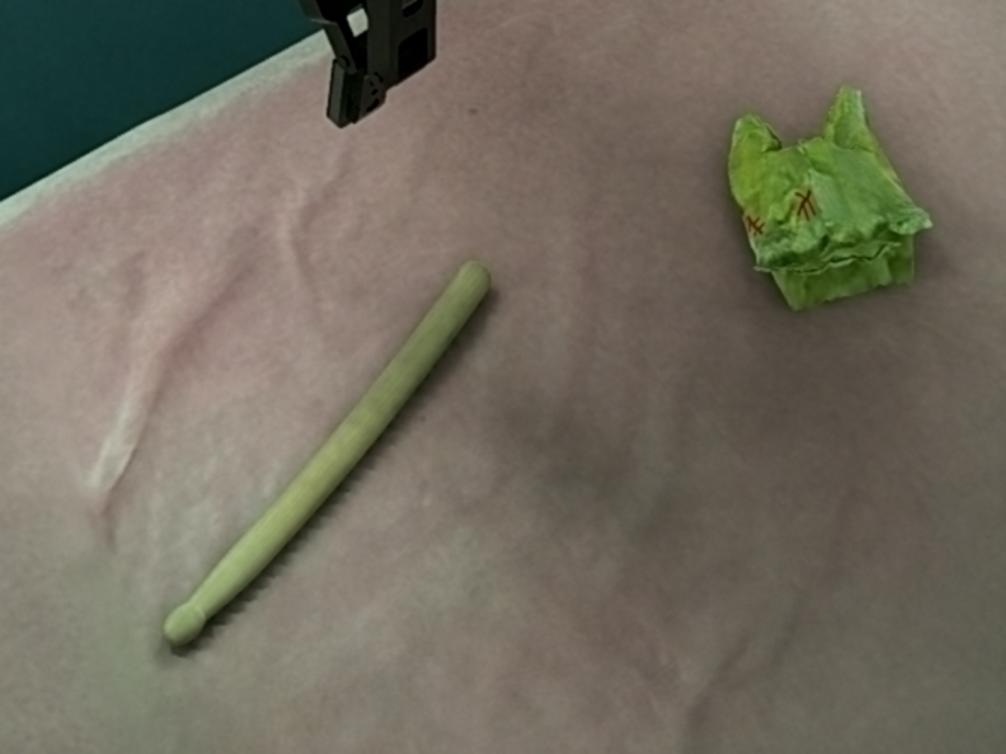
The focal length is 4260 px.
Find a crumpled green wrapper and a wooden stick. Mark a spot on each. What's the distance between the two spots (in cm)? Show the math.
Crumpled green wrapper: pixel (790, 204), depth ~ 190.6 cm
Wooden stick: pixel (366, 416), depth ~ 182.6 cm
Offset in the image plane ~ 20.9 cm
Depth offset = 190.6 - 182.6 = 8.0 cm
Straight-line distance = sqrt(offset in the image plane**2 + depth offset**2) = sqrt(20.9**2 + 8.0**2) = 22.4 cm
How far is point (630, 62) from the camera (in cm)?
199.0
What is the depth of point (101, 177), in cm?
191.7
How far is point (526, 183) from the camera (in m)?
1.938
